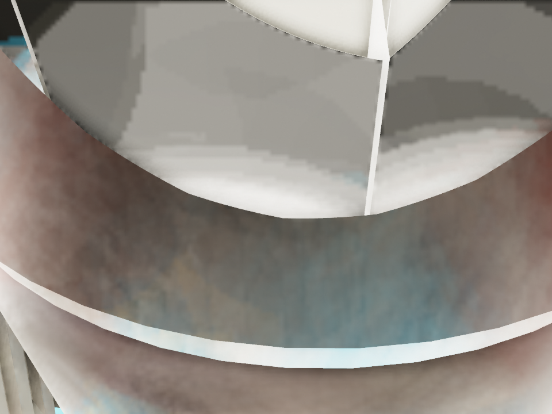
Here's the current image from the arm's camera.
Seen from the camera, the spot at [186, 408] lies at a depth of 1 inch.
